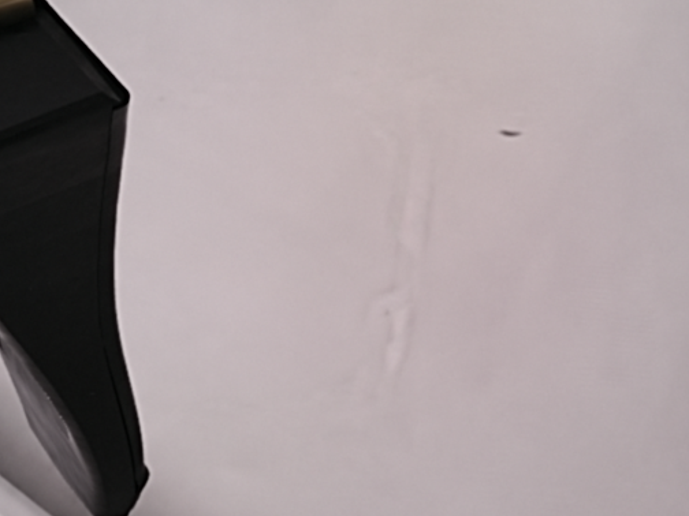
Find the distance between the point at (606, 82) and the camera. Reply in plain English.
About 411 mm.
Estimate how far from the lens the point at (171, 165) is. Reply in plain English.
Around 413 mm.
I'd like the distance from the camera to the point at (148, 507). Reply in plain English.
Estimated at 369 mm.
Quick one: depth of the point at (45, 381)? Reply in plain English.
That's 200 mm.
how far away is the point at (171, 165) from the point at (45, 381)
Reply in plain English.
My estimate is 215 mm.
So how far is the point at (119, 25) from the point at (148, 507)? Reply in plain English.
I'd say 119 mm.
